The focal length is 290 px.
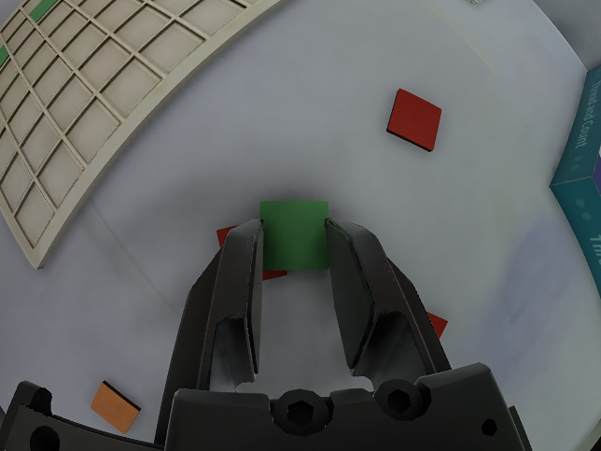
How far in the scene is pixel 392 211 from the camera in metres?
0.124

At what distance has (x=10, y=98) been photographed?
0.351 feet

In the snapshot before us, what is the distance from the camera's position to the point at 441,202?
126 millimetres

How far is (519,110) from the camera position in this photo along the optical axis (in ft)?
0.438

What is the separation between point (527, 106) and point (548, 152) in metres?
0.032

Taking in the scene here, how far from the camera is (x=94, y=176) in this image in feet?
0.359

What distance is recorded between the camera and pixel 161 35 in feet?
0.381

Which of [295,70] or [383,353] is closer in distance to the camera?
[383,353]

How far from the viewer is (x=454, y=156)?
0.420ft

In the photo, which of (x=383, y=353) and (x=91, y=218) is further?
(x=91, y=218)

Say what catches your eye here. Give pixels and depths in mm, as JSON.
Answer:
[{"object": "grid board", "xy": [146, 10], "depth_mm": 116}, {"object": "red tile", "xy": [411, 109], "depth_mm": 124}, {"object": "orange tile", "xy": [112, 409], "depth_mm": 108}]

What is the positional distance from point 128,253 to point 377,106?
0.135 metres

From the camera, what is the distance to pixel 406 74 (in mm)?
128

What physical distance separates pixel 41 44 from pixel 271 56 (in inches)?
6.43

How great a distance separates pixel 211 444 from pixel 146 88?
145 mm

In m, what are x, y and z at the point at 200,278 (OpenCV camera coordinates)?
(-0.025, 0.013, 0.067)

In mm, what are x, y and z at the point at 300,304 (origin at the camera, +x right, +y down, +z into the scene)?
(0, 34, 120)
